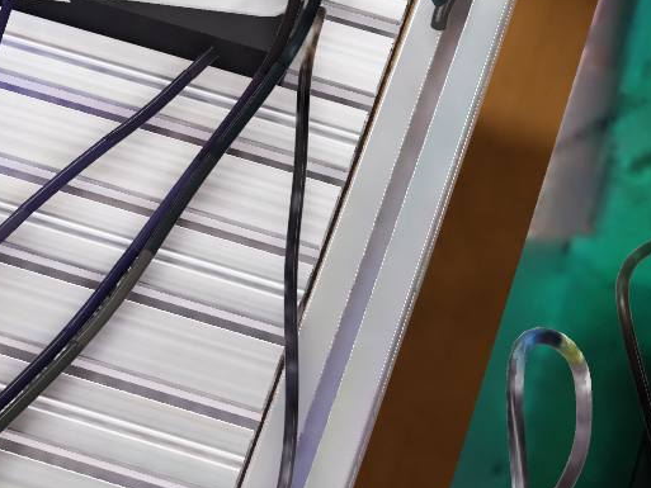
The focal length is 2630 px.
(1) If you measured from the camera, would the surface at [206, 119] or the surface at [489, 297] be closer?
Solution: surface at [206, 119]
(2) If you measured from the camera, would the surface at [307, 148] or the surface at [548, 79] be closer?
Solution: surface at [307, 148]
(3) Does the surface at [570, 288] lie beyond 2000 mm of the camera? Answer yes or no.
Solution: No
(4) distance the surface at [206, 119] and the surface at [307, 148]
(Unit: mm)
Solution: 47
(5) How far is the surface at [636, 301] from where the picture was taken? (Unit: mm)
Solution: 1144
(6) Work out how far the surface at [175, 31] is from the camera's viewpoint. (Unit: mm)
Solution: 1132
(7) What's the length of the vector from the surface at [548, 79] to the surface at [570, 288]? (Unit: mm)
Solution: 898
